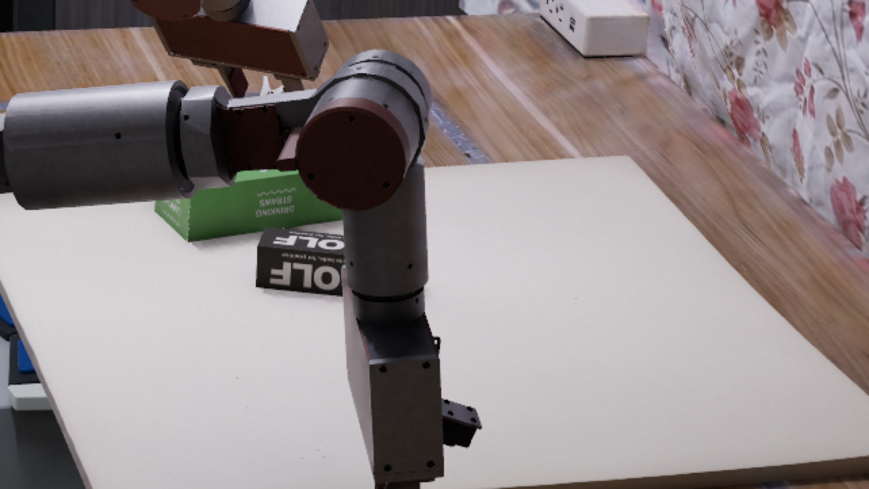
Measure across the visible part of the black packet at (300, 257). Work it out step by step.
Physical size ~ 5.1 cm
Endpoints: (297, 290), (303, 231)
Size in pixels = sqrt((303 - 297)**2 + (290 - 231)**2) = 59 px
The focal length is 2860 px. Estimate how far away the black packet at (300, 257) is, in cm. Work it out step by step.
Distance = focal length * physical size / size in pixels = 2860 * 5.1 / 59 = 247.2 cm
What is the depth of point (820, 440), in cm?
212.9
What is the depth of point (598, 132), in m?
2.755
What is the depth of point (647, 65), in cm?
294.2
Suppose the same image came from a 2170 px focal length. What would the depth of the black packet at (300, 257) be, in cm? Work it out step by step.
Distance = focal length * physical size / size in pixels = 2170 * 5.1 / 59 = 187.6 cm
